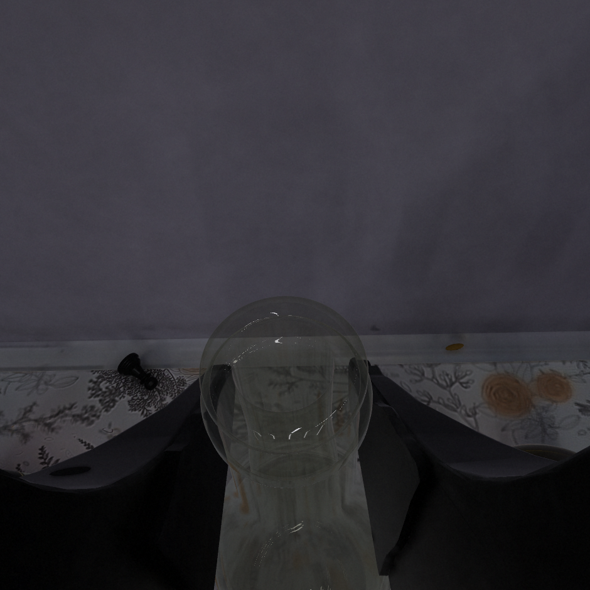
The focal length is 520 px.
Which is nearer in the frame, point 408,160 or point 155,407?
point 408,160

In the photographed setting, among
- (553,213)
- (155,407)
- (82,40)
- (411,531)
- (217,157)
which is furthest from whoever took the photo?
(155,407)

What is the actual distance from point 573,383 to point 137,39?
16.12 inches

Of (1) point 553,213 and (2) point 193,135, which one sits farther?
(1) point 553,213

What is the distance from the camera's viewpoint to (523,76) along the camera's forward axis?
27.3 cm

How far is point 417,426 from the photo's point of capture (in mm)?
91

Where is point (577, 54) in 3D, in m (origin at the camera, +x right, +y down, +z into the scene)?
(0.142, -0.121, 0.265)

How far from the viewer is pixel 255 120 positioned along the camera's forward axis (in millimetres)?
290

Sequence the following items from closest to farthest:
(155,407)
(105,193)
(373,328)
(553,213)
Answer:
(105,193)
(553,213)
(155,407)
(373,328)

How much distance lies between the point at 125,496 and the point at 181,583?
0.110ft

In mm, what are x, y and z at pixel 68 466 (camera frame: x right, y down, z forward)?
(-32, 24, 72)

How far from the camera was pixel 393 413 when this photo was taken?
9.7cm

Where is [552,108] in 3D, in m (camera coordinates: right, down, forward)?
(0.142, -0.103, 0.289)

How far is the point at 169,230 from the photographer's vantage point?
35.9 centimetres

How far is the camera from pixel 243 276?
402 millimetres

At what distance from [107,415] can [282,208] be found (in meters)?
0.223

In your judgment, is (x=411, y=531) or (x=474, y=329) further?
(x=474, y=329)

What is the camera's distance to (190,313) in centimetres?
44.0

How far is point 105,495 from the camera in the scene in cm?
5.5

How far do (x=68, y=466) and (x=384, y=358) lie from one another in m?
0.405

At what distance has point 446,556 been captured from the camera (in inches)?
2.83

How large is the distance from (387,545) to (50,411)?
1.258ft

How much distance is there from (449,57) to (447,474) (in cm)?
24.9
